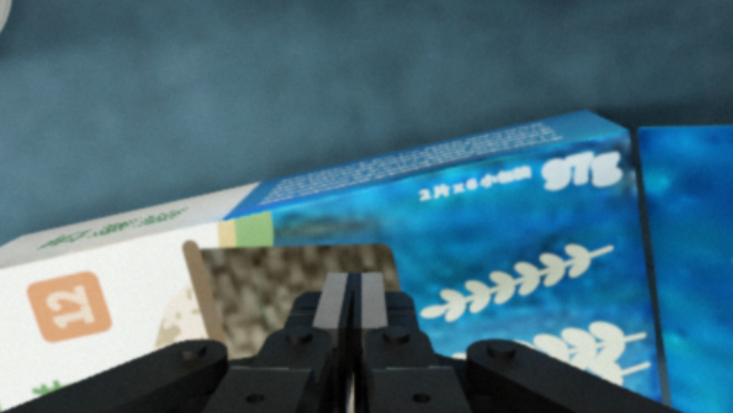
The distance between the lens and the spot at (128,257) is 18.9 centimetres.
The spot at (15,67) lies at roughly 22.5 centimetres from the camera.
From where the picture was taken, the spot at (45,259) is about 19.0 centimetres away.
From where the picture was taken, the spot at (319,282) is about 19.0 centimetres away.
